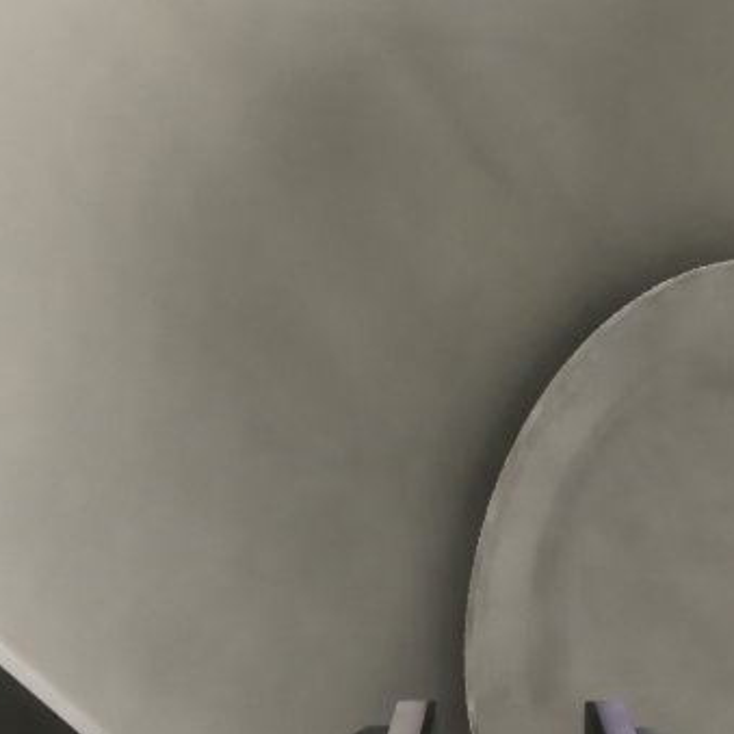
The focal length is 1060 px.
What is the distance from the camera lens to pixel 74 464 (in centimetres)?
22.4

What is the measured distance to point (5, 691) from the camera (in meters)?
0.408

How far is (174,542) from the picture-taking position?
232 millimetres

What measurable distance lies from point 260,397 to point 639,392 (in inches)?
3.92

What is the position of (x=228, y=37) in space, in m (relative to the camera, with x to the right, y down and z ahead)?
(-0.029, -0.071, 0.236)

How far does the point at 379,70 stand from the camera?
25.0 cm

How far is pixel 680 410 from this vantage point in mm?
280

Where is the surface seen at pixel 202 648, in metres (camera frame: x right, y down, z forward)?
(-0.035, 0.061, 0.235)

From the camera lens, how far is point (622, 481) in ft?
0.896

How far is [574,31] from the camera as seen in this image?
0.889ft

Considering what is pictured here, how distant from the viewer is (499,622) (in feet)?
0.807

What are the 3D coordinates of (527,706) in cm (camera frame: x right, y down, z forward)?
(4.0, 8.3, 25.5)

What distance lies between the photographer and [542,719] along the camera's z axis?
26.0cm
